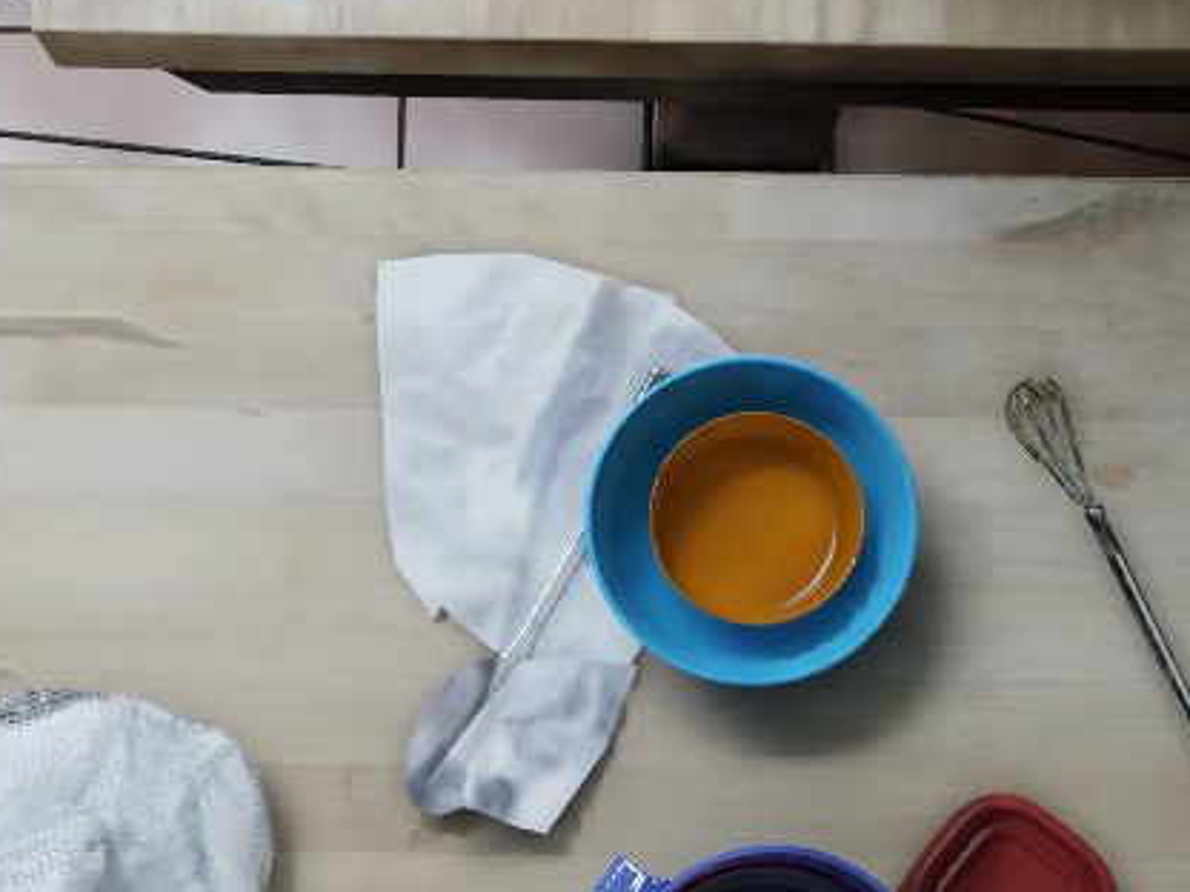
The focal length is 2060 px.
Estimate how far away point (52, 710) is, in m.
0.724
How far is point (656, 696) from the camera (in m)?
0.758
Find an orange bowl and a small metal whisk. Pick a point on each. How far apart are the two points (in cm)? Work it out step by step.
Orange bowl: at (788, 498), depth: about 75.7 cm
Small metal whisk: at (1137, 593), depth: about 75.1 cm
Difference in the image plane: about 13.1 cm
Depth difference = 75.7 - 75.1 = 0.6 cm
Distance = sqrt(difference in the image plane^2 + depth difference^2) = sqrt(13.1^2 + 0.6^2) = 13.1 cm
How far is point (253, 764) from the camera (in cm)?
75.9
